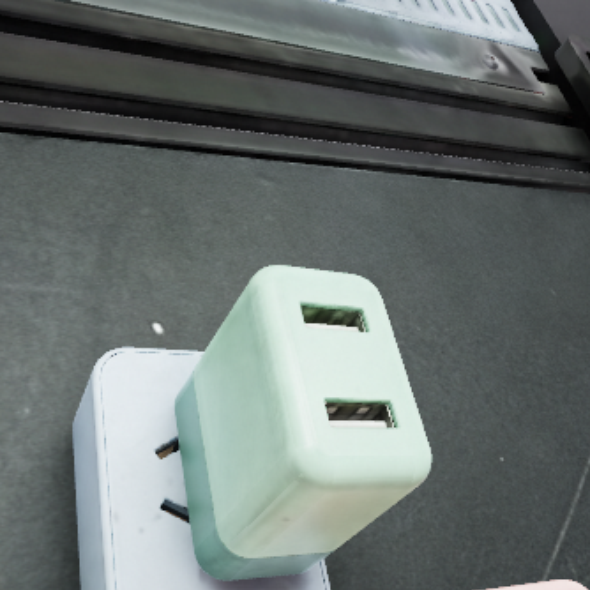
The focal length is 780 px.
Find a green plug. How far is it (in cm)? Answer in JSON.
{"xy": [272, 387], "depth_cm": 12.1}
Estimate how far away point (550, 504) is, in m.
0.23
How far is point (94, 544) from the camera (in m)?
0.15
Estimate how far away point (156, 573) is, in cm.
14.0
